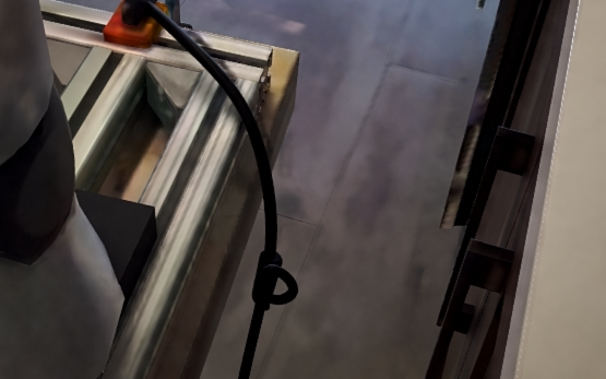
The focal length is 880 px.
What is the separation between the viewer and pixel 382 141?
1.65 metres

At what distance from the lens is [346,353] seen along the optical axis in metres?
1.34

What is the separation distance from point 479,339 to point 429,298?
844mm

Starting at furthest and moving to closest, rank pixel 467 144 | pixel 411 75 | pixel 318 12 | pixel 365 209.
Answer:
pixel 318 12 → pixel 411 75 → pixel 365 209 → pixel 467 144

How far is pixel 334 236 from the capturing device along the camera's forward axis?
1488 mm

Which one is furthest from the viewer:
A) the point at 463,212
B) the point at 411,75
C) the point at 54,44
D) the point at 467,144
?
the point at 411,75

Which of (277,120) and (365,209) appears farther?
(365,209)

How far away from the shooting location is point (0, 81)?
0.27m

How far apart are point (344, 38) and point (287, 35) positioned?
4.74 inches

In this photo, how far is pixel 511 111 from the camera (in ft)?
3.57

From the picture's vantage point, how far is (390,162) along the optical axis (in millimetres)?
1613

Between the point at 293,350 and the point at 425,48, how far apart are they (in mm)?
791

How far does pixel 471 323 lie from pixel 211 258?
0.939 ft

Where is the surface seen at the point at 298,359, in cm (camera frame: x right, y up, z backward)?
(-0.7, -25.6, -132.4)

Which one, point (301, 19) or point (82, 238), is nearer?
point (82, 238)

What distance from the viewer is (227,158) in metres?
0.51

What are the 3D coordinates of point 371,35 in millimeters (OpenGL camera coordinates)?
(147, 328, -1861)

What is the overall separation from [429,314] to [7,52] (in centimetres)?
119.4

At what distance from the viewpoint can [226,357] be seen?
131.8cm

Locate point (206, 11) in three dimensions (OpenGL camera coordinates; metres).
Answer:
(-0.207, 0.384, -1.878)

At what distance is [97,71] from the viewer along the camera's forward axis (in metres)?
0.55

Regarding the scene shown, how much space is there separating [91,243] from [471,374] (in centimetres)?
29.4
